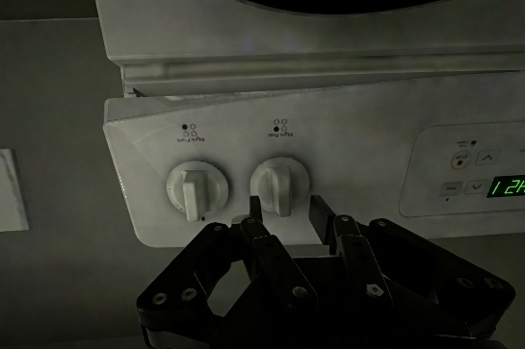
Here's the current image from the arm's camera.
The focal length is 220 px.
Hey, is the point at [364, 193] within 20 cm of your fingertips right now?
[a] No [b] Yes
[b]
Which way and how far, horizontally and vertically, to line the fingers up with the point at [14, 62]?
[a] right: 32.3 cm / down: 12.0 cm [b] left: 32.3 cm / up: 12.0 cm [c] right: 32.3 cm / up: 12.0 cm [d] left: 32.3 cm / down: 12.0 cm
[b]
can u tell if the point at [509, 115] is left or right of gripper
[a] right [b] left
[a]
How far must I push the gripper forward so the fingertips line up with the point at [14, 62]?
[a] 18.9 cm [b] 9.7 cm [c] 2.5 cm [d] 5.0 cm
[a]
